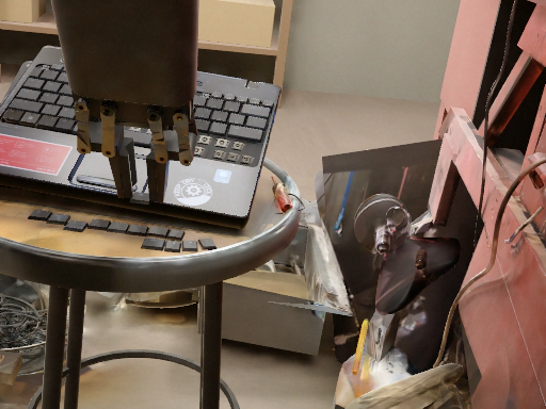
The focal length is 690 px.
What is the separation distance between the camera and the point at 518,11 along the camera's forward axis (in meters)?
1.033

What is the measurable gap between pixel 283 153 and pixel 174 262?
6.562 feet

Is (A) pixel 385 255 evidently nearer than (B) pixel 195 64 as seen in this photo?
No

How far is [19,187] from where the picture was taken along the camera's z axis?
656 millimetres

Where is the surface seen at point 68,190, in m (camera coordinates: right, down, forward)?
(-0.191, -0.013, 0.645)

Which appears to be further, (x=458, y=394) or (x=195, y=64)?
(x=458, y=394)

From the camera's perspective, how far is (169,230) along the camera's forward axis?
63.3cm

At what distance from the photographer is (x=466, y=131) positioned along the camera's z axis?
3.406 feet

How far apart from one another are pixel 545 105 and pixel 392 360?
1.861ft

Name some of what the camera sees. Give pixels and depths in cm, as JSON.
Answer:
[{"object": "power cord", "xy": [496, 243], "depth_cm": 67.5}]

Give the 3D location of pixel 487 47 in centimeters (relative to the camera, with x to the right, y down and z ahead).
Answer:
(33.6, -24.6, 107.7)

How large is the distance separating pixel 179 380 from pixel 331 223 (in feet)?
1.508

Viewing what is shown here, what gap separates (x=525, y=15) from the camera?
103.4cm

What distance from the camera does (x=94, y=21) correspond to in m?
0.452

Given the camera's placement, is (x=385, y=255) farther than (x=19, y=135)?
Yes

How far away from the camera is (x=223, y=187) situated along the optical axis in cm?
65.8

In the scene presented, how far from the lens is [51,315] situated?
712 mm

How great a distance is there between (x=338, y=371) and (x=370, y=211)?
37.0 centimetres
